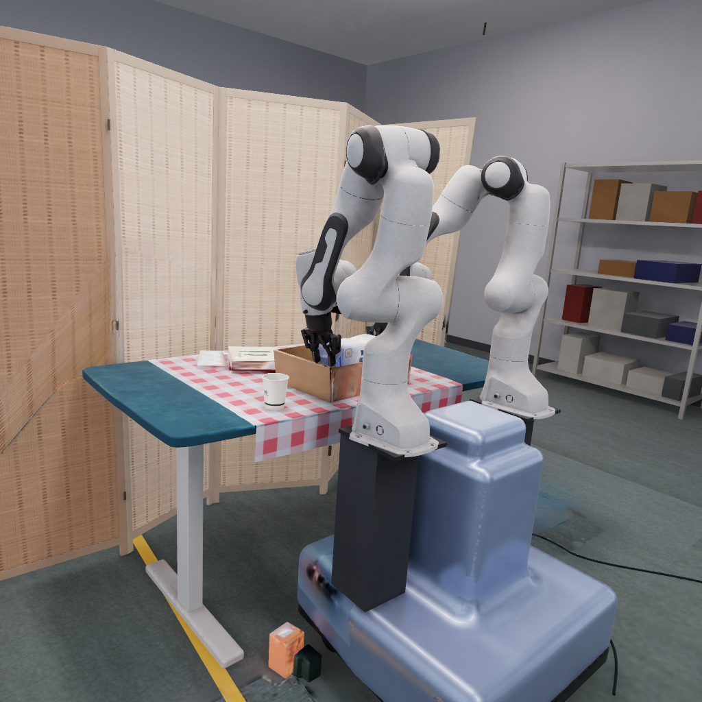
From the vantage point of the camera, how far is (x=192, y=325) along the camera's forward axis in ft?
7.25

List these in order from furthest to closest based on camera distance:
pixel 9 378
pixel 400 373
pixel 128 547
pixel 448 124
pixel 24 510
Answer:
pixel 448 124, pixel 128 547, pixel 24 510, pixel 9 378, pixel 400 373

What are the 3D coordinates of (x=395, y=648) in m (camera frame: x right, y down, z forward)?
(0.105, 0.700, 1.340)

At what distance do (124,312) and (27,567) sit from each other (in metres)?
0.90

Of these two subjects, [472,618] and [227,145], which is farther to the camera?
[227,145]

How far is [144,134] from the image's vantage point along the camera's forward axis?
186.0 cm

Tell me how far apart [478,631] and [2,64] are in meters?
1.94

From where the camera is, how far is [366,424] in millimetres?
1343

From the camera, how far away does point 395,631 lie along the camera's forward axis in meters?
1.37

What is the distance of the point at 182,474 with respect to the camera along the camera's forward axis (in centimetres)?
169.8

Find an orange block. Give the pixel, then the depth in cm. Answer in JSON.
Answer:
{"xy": [284, 644], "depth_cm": 156.2}

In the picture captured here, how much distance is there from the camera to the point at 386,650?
1355 mm

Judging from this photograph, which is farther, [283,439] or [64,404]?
[64,404]

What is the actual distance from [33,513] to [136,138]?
1.26 m

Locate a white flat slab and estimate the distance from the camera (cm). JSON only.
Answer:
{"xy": [207, 358], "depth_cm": 196.8}

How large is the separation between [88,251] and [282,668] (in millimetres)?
1363

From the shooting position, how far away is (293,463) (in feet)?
8.43

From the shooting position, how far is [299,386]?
171.0cm

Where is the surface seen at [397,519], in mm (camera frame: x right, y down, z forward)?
(117, 420, 1424)

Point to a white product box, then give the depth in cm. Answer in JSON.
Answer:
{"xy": [236, 358], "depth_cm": 187.3}

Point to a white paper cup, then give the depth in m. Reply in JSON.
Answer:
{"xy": [278, 380], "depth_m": 1.575}
